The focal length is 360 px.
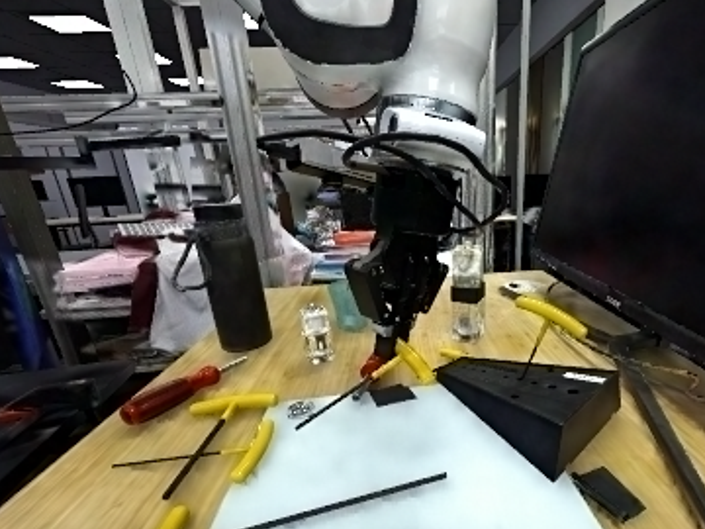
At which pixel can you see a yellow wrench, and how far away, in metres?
[427, 373], 0.312 metres

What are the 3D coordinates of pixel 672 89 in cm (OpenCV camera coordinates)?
(41.3, -22.3, 40.9)

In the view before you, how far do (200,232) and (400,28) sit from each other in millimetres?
412

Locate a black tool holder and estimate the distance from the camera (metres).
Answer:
[537,416], 0.289 metres

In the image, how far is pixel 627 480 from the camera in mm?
253

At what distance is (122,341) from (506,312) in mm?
1200

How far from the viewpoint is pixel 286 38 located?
293mm

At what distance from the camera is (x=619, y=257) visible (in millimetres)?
455

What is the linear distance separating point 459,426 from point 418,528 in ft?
0.412

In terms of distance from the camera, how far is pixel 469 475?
0.292 metres

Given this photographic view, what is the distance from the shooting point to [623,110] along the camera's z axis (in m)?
0.512

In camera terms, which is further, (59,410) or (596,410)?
(59,410)

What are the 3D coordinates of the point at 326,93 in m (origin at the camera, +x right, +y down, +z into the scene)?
(-0.013, -0.149, 0.355)

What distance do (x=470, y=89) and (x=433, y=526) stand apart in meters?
0.345

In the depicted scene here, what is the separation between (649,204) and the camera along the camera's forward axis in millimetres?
413

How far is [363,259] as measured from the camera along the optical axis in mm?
311

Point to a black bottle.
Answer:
(243, 326)

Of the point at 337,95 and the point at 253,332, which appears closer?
the point at 337,95

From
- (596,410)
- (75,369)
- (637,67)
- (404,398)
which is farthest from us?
(75,369)

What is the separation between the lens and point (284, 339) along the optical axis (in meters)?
0.670
